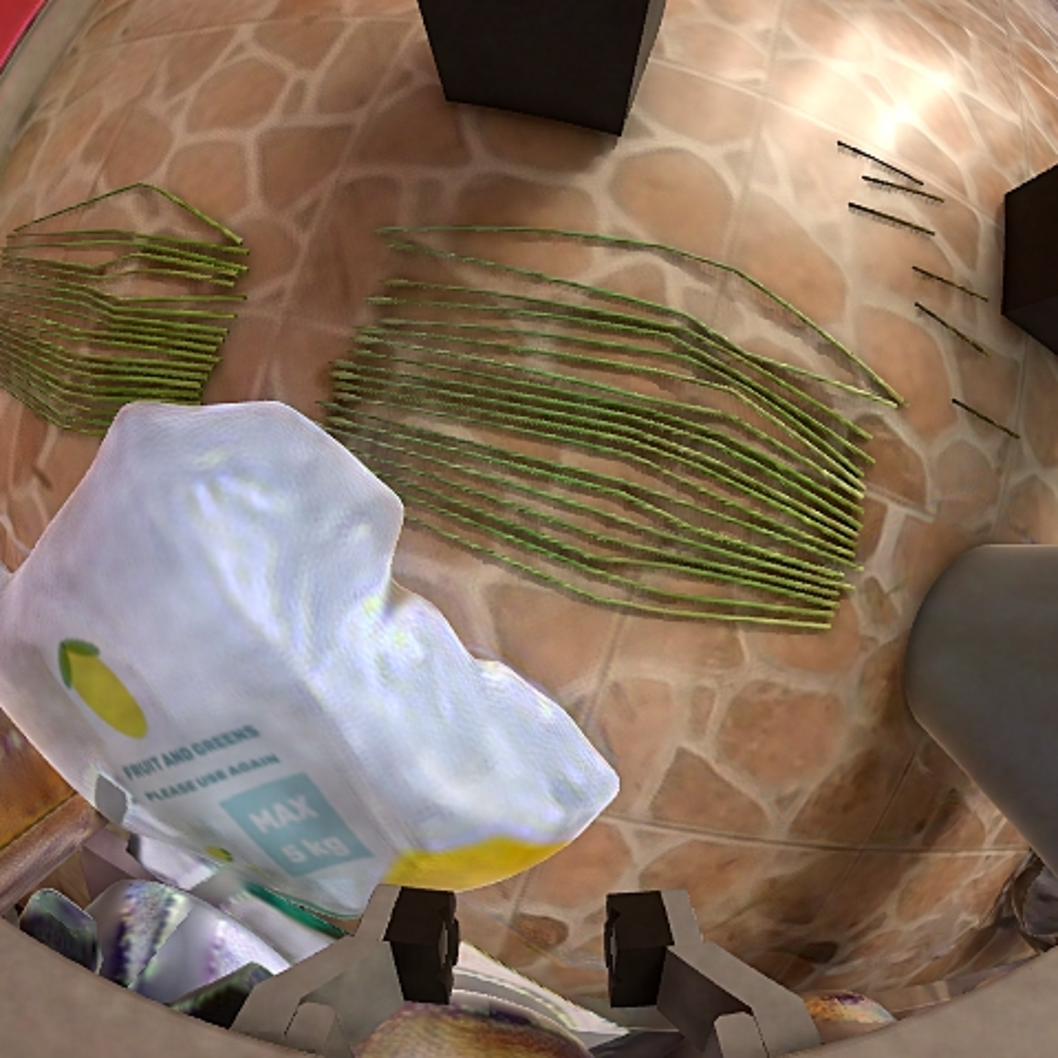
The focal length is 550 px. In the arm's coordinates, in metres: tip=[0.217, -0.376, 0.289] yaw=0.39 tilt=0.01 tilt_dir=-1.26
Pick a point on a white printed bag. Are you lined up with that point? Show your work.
White printed bag: pixel (173, 688)
Where the gripper would land: (545, 598)
Error right in the picture ≈ -0.180 m
Error up in the picture ≈ -0.016 m
Picture right, in the arm's axes = (cos(yaw), sin(yaw)) = (cos(0.39), sin(0.39)) = (0.925, 0.380)
Picture up, in the arm's axes = (-sin(yaw), cos(yaw)) = (-0.380, 0.925)
Move = error right * picture right + error up * picture up = -0.180 * (0.925, 0.380) + (-0.016) * (-0.380, 0.925) = (-0.160, -0.083) m
Target = tip + move = (0.217, -0.376) + (-0.160, -0.083) = (0.057, -0.459) m
Length of the move = sqrt((-0.160)^2 + (-0.083)^2) = 0.180 m
Lined up (within 0.02 m)? 0.180 >= 0.02, so no
